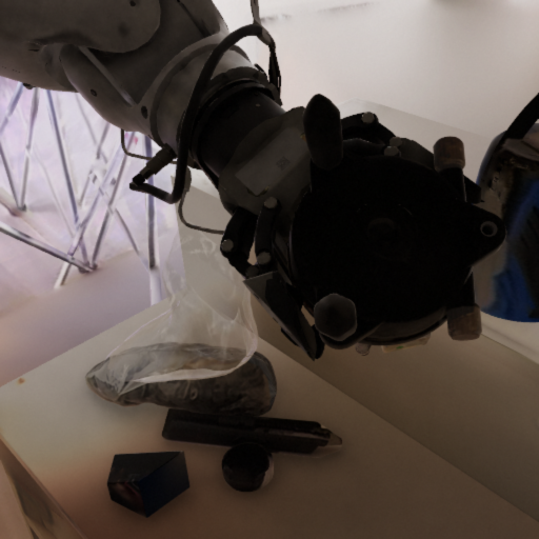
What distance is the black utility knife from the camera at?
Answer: 63.6 cm
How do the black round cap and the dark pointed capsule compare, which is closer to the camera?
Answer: The dark pointed capsule
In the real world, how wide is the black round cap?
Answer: 4.3 cm
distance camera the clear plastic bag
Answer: 63.0 cm
